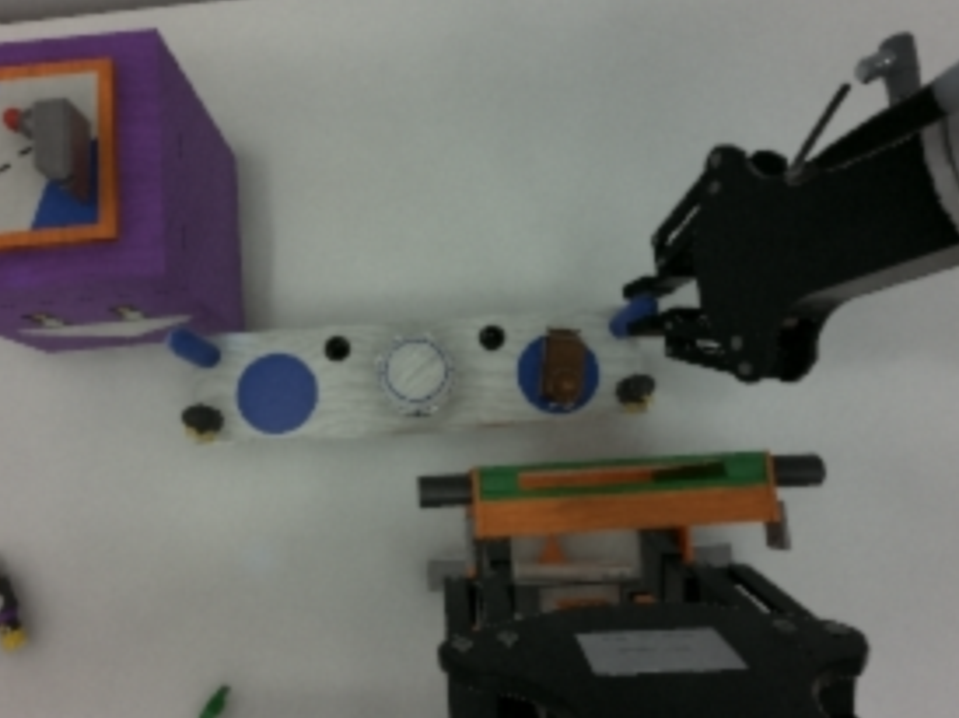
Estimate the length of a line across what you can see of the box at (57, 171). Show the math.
Actual size ≈ 15.2 cm
Edges: (45, 38), (73, 349)
Size in pixels = √((73 - 45)² + (349 - 38)²) = 312 px
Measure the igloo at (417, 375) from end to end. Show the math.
Actual size ≈ 3.7 cm
Edges: (388, 346), (444, 402)
Size in pixels = √((444 - 388)² + (402 - 346)²) = 79 px
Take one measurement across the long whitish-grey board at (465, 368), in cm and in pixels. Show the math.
Actual size ≈ 23.0 cm
Edges: (192, 387), (640, 357)
Size in pixels = √((640 - 192)² + (387 - 357)²) = 449 px
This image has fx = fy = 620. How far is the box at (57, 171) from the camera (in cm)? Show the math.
Distance from the camera = focal length · actual size / size in pixels = 620 · 15.2 / 312 = 30.2 cm
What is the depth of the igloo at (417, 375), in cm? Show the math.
Distance from the camera = focal length · actual size / size in pixels = 620 · 3.7 / 79 = 29.0 cm
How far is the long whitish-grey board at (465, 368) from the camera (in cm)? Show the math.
Distance from the camera = focal length · actual size / size in pixels = 620 · 23.0 / 449 = 31.8 cm
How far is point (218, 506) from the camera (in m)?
0.352
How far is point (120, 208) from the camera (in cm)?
25.9
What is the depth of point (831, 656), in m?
0.123
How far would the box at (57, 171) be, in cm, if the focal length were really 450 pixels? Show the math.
Distance from the camera = focal length · actual size / size in pixels = 450 · 15.2 / 312 = 21.9 cm
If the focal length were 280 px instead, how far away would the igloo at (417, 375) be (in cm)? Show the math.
Distance from the camera = focal length · actual size / size in pixels = 280 · 3.7 / 79 = 13.1 cm
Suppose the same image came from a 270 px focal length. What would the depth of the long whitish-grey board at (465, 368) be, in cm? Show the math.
Distance from the camera = focal length · actual size / size in pixels = 270 · 23.0 / 449 = 13.8 cm
